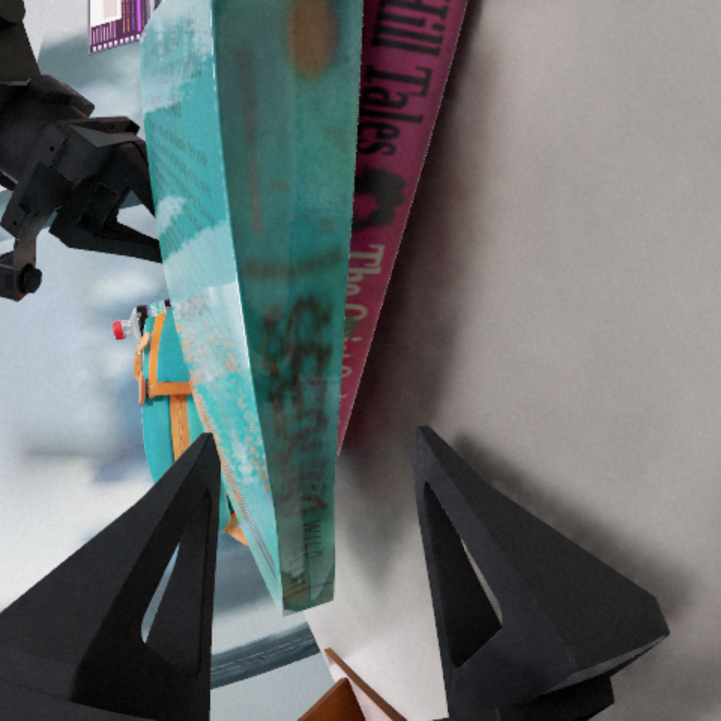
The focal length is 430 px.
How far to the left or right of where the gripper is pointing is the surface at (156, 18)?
left by 4.5 centimetres
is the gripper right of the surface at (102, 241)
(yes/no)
yes
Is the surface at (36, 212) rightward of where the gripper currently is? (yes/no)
no
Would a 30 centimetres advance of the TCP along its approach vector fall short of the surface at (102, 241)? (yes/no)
no
